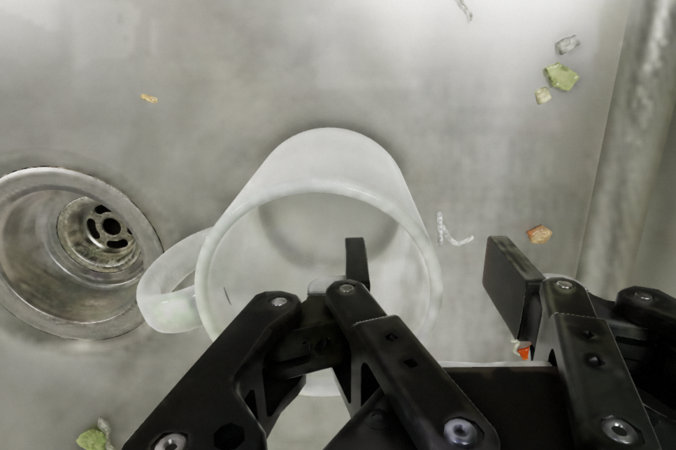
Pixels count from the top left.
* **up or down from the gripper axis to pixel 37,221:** down
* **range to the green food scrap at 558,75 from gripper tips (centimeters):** 12
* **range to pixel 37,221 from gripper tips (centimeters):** 26
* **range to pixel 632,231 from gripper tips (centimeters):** 14
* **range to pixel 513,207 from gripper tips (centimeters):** 10
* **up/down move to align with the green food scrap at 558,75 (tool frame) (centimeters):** up by 6
